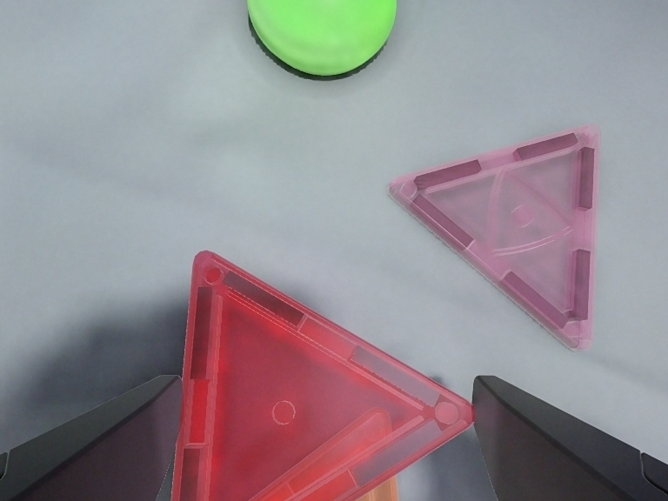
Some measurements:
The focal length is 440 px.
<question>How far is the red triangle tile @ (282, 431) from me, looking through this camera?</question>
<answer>9.3 cm</answer>
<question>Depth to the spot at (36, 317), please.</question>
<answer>11.5 cm</answer>
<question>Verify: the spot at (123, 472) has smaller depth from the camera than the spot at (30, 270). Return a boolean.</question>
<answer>true</answer>
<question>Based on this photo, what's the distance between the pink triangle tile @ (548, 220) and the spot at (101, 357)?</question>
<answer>12.9 cm</answer>
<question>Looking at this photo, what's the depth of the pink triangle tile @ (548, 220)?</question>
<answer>13.1 cm</answer>
